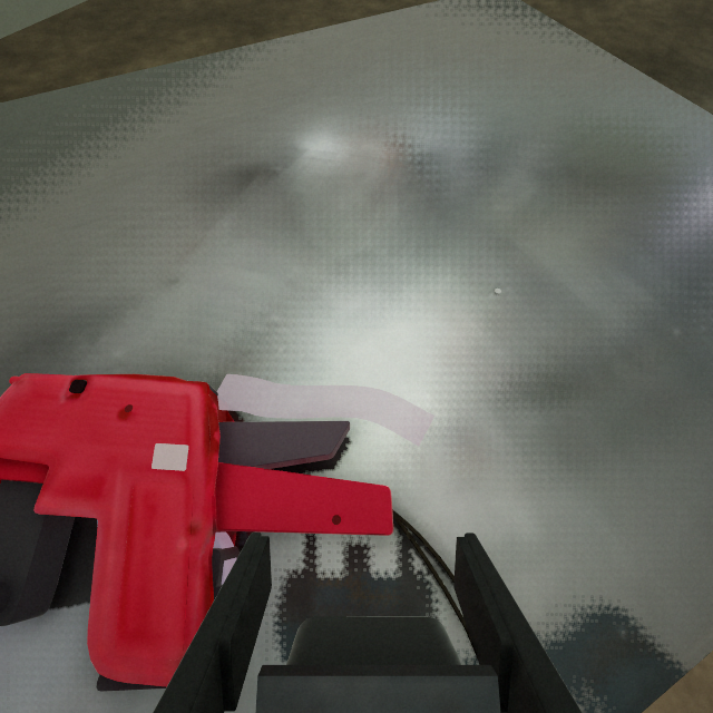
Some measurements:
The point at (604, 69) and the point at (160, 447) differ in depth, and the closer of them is the point at (160, 447).
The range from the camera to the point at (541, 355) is 26.0 centimetres.
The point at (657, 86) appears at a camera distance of 42.9 centimetres.
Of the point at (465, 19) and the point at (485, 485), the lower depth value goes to the point at (485, 485).
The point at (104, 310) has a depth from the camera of 27.6 centimetres.
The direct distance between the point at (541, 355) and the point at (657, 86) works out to 44.4 centimetres.
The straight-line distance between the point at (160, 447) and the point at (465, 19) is 68.6 centimetres.
